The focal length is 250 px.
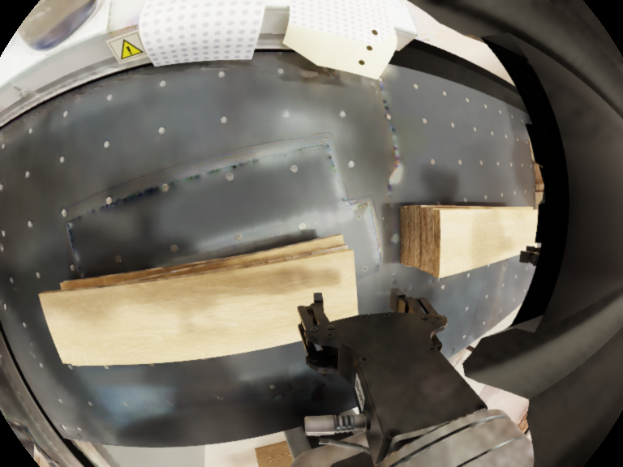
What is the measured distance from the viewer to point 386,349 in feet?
0.36

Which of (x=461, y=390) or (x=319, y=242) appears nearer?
(x=461, y=390)

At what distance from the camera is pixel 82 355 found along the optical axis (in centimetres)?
16.9

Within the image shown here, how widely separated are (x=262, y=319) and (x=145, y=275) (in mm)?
147

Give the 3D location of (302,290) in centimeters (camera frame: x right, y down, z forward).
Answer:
(-0.9, 5.8, 24.5)

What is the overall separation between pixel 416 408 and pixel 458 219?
0.29 meters

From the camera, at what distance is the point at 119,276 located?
22.6 cm

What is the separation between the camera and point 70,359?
0.531 ft

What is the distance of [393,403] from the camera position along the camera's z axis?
2.86 inches

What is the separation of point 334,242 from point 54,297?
33.6cm

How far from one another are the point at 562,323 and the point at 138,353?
29.7 centimetres

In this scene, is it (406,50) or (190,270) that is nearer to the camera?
(190,270)

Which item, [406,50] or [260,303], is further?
[406,50]

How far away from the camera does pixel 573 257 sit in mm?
9

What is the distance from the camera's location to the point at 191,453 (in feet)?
2.74

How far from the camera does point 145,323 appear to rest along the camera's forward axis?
0.644ft

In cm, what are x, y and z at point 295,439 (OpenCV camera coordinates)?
(-3.3, 42.7, 38.5)

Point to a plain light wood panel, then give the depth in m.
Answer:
[236, 299], 0.225 m
